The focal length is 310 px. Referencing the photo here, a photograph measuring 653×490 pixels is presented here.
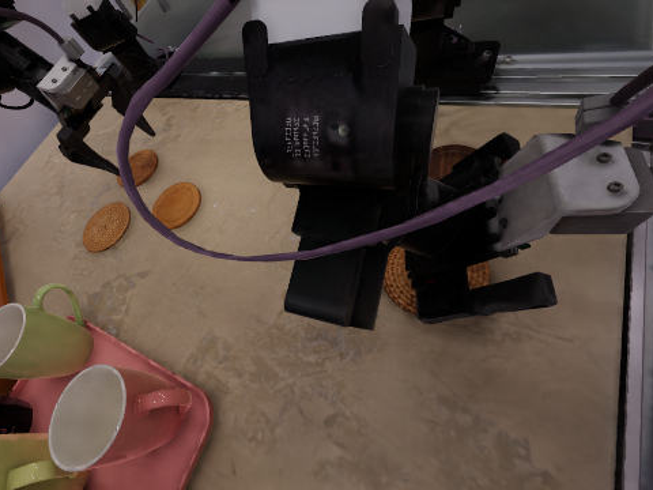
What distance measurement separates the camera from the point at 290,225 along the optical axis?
0.421 m

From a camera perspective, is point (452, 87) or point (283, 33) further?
point (452, 87)

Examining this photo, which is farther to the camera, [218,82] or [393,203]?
[218,82]

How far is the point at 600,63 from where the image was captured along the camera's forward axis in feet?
1.400

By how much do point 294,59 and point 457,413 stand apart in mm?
309

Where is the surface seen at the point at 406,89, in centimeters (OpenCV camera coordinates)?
(3.2, -6.7, 13.6)

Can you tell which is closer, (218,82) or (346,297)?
(346,297)

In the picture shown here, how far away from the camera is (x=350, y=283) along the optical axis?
16.7 cm

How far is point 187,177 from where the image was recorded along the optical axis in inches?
20.14

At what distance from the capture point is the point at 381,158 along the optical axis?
0.132 metres

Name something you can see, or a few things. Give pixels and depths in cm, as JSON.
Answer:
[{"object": "light green cup", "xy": [37, 354], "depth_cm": 31.4}, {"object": "plain tan coaster", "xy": [182, 203], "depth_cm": 47.7}, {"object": "pink cup", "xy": [110, 396], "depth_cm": 30.2}, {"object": "woven tan coaster", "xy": [99, 240], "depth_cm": 48.0}]

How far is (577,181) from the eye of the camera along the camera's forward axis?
0.178 m

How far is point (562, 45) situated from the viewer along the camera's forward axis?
0.453m

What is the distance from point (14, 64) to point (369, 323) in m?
0.543

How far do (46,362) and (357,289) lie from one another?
39.6 centimetres

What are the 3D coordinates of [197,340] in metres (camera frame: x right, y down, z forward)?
(-0.166, 0.121, 0.370)

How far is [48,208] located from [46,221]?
0.035 metres

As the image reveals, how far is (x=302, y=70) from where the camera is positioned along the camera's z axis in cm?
12.5
